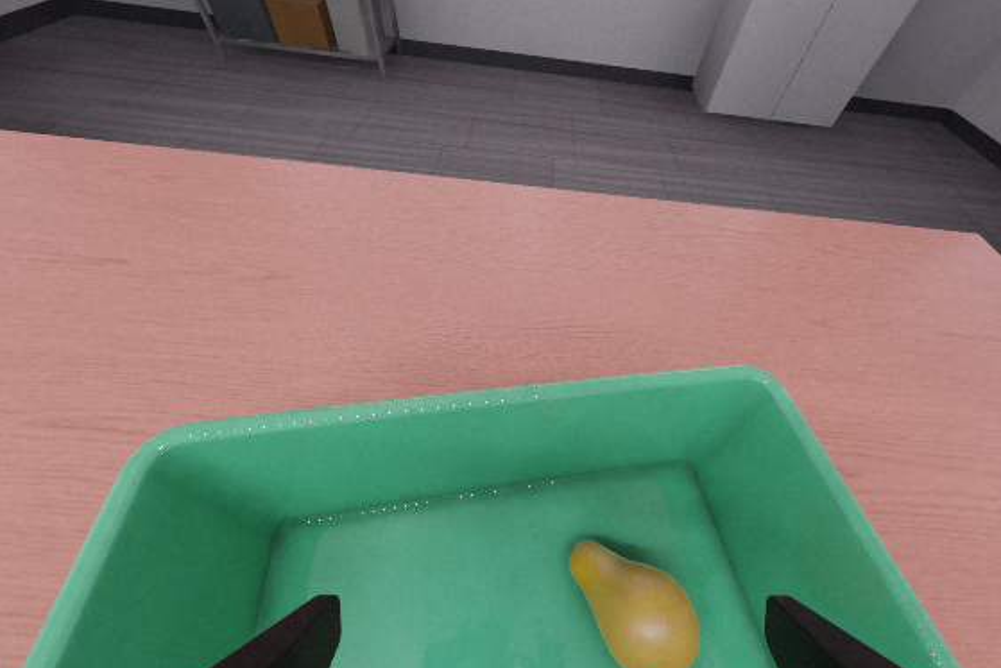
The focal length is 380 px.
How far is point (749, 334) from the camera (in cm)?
47.5
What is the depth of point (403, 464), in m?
0.275
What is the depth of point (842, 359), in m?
0.465
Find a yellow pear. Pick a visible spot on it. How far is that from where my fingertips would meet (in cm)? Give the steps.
Where the fingertips would meet: at (552, 618), depth ≈ 7.8 cm
Yellow pear: at (636, 627), depth ≈ 23.4 cm
Ahead = object depth − fingertip depth = 23.4 − 7.8 = 15.6 cm
Right of the fingertips ≈ 5.5 cm
Down from the fingertips ≈ 12.4 cm
Straight-line distance = √(ahead² + right² + down²) = √(15.6² + 5.5² + 12.4²) = 20.7 cm
